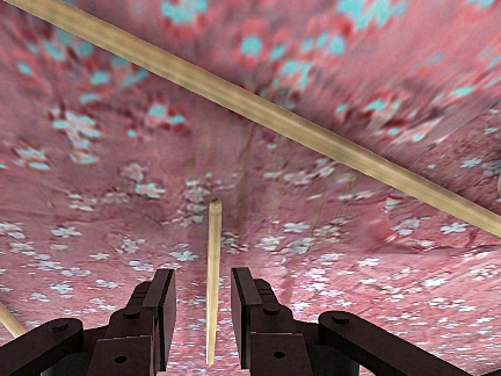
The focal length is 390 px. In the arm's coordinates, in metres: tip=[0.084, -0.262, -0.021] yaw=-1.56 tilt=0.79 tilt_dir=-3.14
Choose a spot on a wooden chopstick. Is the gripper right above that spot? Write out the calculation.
Wooden chopstick: at (213, 231)
Where the gripper would land: (203, 229)
Offset right in the image ≈ 0.005 m
Offset up in the image ≈ 0.009 m
Image right, in the arm's axes = (cos(yaw), sin(yaw)) = (cos(-1.56), sin(-1.56)) = (0.011, -1.000)
Image up, in the arm's axes = (-sin(yaw), cos(yaw)) = (1.000, 0.011)
Move = offset right × image right + offset up × image up = 0.005 × (0.011, -1.000) + 0.009 × (1.000, 0.011) = (0.009, -0.005) m
Goal = tip + move = (0.084, -0.262) + (0.009, -0.005) = (0.093, -0.267) m
Distance to move = √(0.009² + (-0.005)²) = 0.010 m
Lined up (within 0.02 m)? 0.010 < 0.02, so yes
